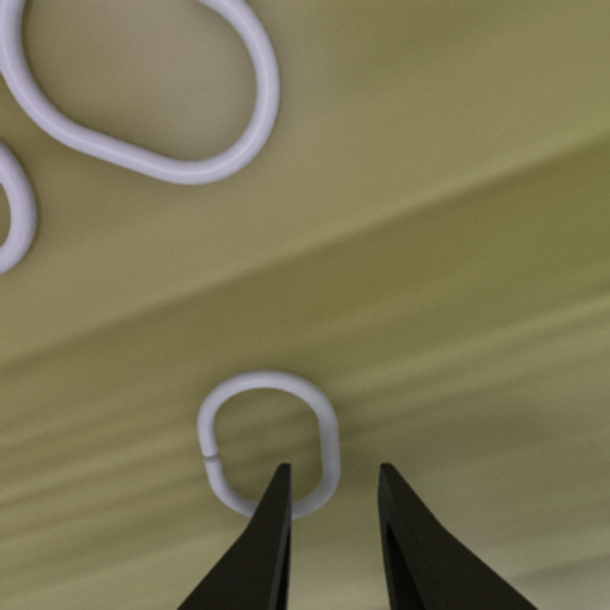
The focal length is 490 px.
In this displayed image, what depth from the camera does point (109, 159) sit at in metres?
0.102

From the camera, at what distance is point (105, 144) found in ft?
0.330

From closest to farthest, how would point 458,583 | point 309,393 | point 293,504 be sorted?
point 458,583
point 309,393
point 293,504

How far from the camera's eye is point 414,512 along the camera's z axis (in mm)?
108

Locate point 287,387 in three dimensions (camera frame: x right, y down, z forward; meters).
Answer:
(-0.004, 0.022, 0.128)

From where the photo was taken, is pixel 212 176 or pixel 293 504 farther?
pixel 293 504

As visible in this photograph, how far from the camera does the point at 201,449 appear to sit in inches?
5.48

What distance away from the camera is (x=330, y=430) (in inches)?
5.31

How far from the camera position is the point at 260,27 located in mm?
92

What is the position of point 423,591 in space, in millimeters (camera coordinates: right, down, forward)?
(22, 54, 93)

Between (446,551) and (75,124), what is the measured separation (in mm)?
112

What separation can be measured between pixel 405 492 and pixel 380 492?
0.019 m

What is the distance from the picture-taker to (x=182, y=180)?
104mm

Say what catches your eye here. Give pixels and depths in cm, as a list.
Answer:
- white plastic ring (211, 409): 13.2 cm

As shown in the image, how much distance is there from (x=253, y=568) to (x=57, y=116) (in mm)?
95

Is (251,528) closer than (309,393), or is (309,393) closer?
(251,528)

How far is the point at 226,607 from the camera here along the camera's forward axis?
79 millimetres
